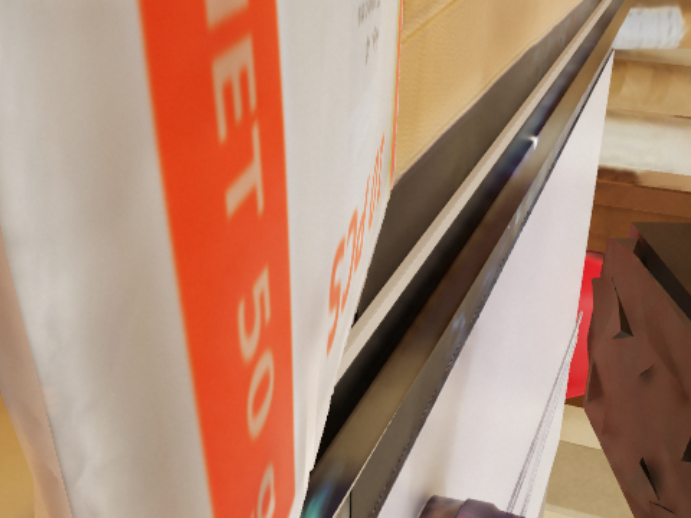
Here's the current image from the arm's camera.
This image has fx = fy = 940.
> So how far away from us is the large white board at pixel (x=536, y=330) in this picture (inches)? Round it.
29in.
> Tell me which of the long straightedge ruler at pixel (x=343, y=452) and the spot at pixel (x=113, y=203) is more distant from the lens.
The long straightedge ruler at pixel (x=343, y=452).
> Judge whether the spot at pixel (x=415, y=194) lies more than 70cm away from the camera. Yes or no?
No.
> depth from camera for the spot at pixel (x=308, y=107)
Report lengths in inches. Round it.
5in.
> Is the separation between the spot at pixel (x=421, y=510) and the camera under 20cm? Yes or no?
No.
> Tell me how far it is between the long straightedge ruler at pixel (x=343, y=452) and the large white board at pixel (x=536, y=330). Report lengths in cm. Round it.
52cm.
